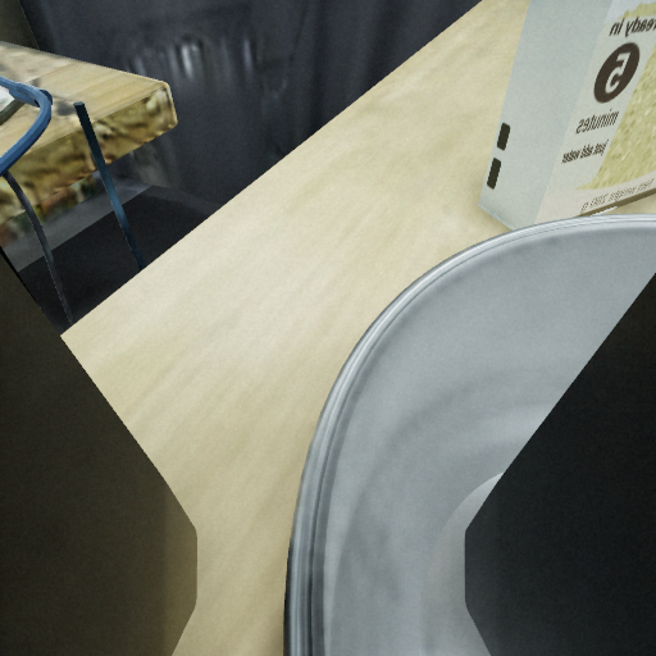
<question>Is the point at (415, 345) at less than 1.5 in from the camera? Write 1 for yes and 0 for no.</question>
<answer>0</answer>
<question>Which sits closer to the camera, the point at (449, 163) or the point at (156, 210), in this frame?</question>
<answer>Measured from the camera, the closer of the point at (449, 163) and the point at (156, 210) is the point at (449, 163).</answer>
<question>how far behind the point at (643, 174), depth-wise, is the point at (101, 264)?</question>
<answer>Behind the point at (643, 174), at a greater camera distance, sits the point at (101, 264), by 48.2 in.</answer>
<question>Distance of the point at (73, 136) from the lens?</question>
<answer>The distance from the camera to the point at (73, 136) comes out to 15.4 in.</answer>
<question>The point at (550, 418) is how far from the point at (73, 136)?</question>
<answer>The point at (550, 418) lies at a distance from the point at (73, 136) of about 18.1 in.</answer>
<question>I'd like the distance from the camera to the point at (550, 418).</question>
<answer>Relative to the camera, the point at (550, 418) sits at a depth of 1.8 in.</answer>
